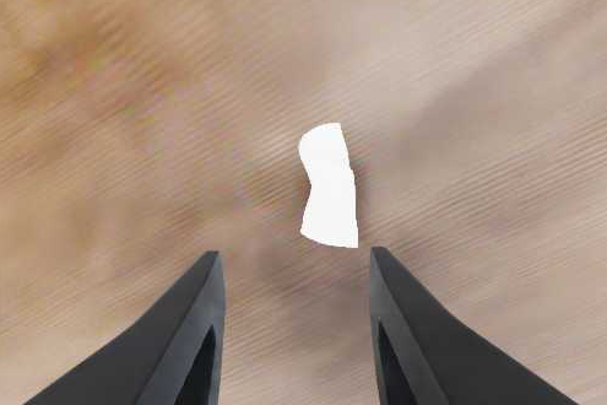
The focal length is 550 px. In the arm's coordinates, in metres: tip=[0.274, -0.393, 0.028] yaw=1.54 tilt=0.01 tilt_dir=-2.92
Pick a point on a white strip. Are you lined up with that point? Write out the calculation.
White strip: pixel (332, 198)
Where the gripper would land: (296, 214)
Gap right in the picture ~ 0.008 m
Gap up in the picture ~ 0.010 m
Picture right, in the arm's axes = (cos(yaw), sin(yaw)) = (cos(1.54), sin(1.54)) = (0.031, 1.000)
Picture up, in the arm's axes = (-sin(yaw), cos(yaw)) = (-1.000, 0.031)
Move = gap right * picture right + gap up * picture up = 0.008 * (0.031, 1.000) + 0.010 * (-1.000, 0.031) = (-0.010, 0.008) m
New position = tip + move = (0.274, -0.393) + (-0.010, 0.008) = (0.264, -0.385) m
Distance to move = sqrt((-0.010)**2 + 0.008**2) = 0.013 m
Lined up (within 0.02 m)? 0.013 < 0.02, so yes
